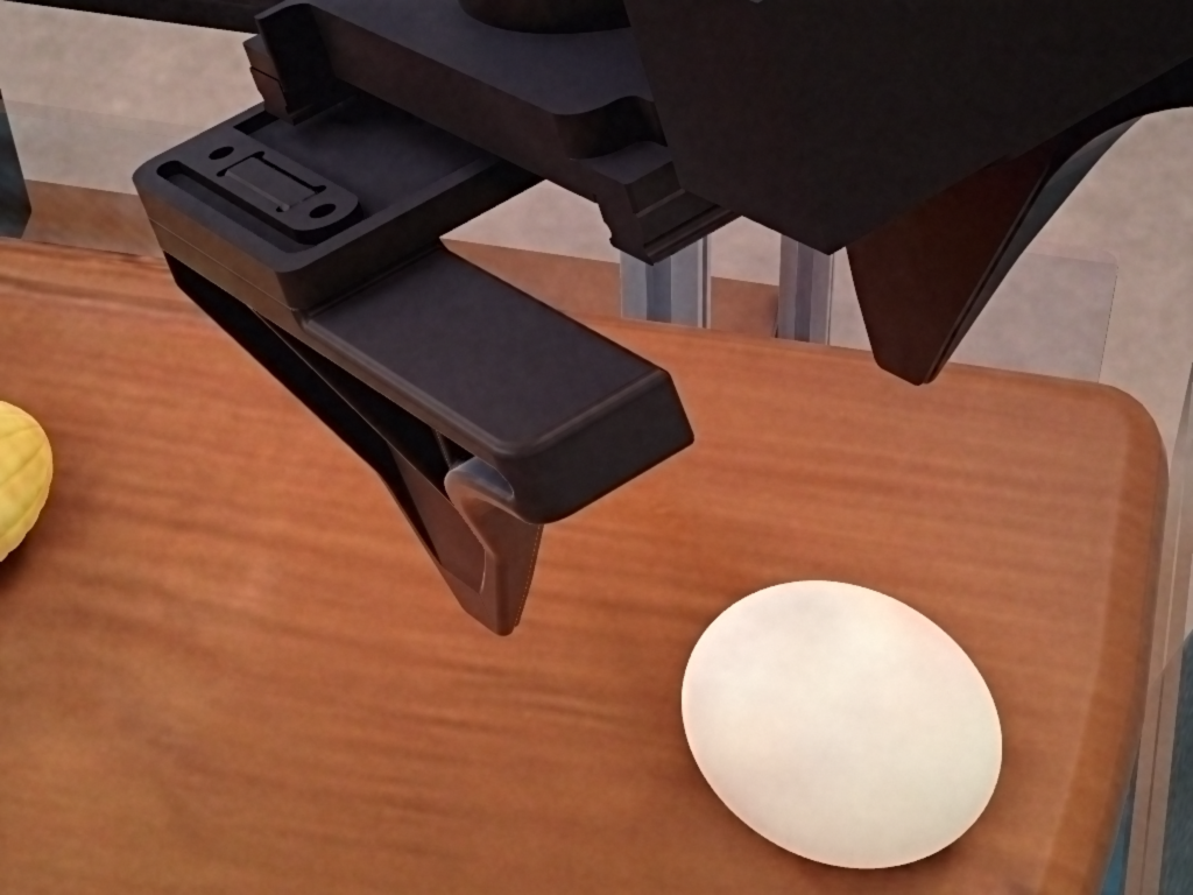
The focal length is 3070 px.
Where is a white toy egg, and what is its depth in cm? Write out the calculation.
Pixel: (887, 698)
Endpoints: (726, 609), (956, 839)
Apparent span = sqrt((956 - 726)**2 + (839 - 609)**2) = 325 px
Actual span ~ 5.0 cm
Depth = focal length * actual span / apparent span = 3070 * 5.0 / 325 = 47.2 cm
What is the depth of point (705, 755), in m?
0.473
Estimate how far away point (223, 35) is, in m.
1.526
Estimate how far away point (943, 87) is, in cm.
27.3
